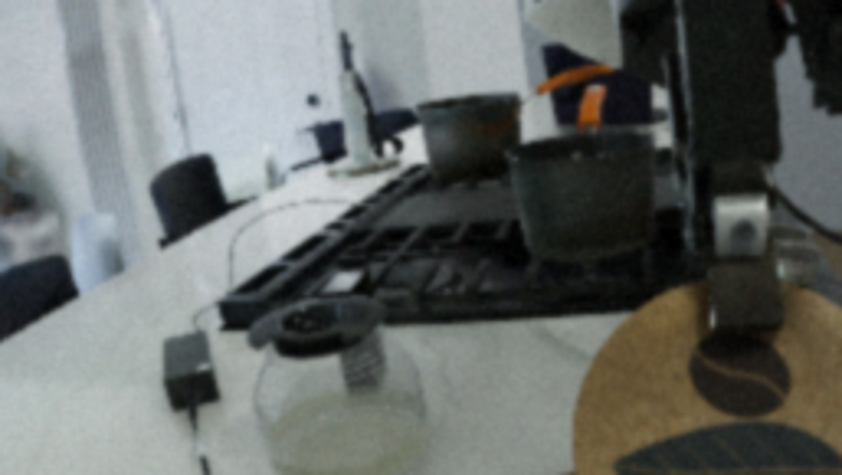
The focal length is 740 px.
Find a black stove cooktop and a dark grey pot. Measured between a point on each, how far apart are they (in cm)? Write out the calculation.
Black stove cooktop: at (630, 286), depth ~ 70.9 cm
Dark grey pot: at (558, 211), depth ~ 76.0 cm
Difference in the image plane ~ 9.9 cm
Depth difference = 76.0 - 70.9 = 5.1 cm
Distance = sqrt(difference in the image plane**2 + depth difference**2) = sqrt(9.9**2 + 5.1**2) = 11.1 cm
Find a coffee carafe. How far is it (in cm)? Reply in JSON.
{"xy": [335, 365], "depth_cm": 44.8}
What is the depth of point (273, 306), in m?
0.772
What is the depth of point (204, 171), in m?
1.907
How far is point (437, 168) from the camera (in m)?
1.278
